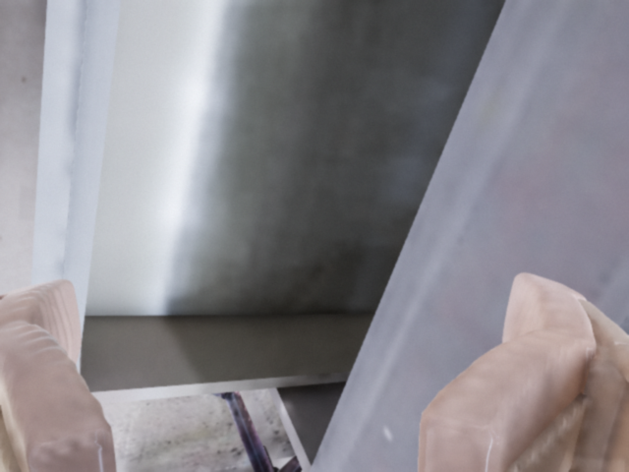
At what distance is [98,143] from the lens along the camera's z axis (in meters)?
0.31

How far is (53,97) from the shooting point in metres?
0.27

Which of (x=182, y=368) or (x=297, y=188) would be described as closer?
(x=182, y=368)

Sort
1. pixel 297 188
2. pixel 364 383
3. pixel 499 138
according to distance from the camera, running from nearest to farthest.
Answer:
pixel 499 138
pixel 364 383
pixel 297 188

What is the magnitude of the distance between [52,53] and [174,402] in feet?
3.42

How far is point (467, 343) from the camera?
10.03 inches

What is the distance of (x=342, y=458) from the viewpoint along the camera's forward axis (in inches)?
13.92

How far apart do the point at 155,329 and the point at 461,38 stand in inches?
18.32

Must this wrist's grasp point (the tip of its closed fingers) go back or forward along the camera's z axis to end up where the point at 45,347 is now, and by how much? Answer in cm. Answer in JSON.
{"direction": "back", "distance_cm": 7.2}

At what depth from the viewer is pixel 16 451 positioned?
6.2 cm

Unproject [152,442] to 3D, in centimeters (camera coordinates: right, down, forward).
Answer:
(-42.1, 53.9, 117.3)

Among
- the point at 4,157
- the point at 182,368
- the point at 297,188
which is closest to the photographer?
the point at 182,368

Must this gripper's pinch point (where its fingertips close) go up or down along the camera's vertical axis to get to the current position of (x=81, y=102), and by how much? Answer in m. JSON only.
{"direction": "up", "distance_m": 0.107}

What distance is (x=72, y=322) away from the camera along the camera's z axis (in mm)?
122

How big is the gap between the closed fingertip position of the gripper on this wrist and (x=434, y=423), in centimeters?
8.7

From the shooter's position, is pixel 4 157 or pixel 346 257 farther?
pixel 4 157

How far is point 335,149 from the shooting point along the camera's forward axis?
0.50 metres

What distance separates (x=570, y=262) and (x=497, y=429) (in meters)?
0.18

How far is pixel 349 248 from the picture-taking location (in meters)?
0.58

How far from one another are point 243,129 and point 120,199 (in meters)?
0.14

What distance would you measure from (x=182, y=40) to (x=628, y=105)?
0.34 m

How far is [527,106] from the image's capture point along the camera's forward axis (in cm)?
23.3

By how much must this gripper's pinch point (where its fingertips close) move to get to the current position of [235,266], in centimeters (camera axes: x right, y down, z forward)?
(-8.6, 1.7, 38.2)

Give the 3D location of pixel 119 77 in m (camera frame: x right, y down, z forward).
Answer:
(-0.167, -0.136, 0.385)

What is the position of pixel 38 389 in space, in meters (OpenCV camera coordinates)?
(-0.037, 0.020, 0.060)

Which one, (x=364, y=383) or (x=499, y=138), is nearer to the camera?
(x=499, y=138)

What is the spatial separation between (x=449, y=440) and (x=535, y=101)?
0.22 metres
